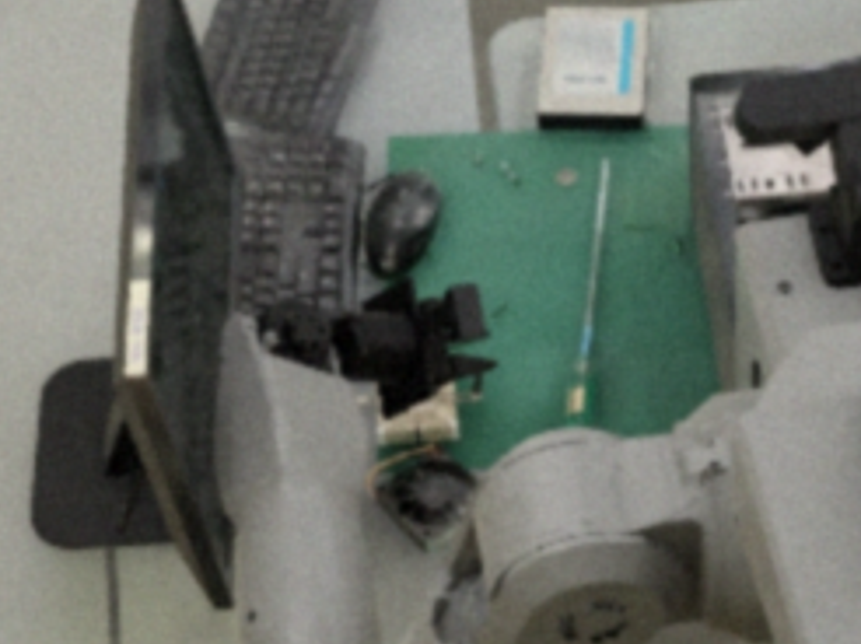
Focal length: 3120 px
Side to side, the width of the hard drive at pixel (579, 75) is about 0.3 feet.
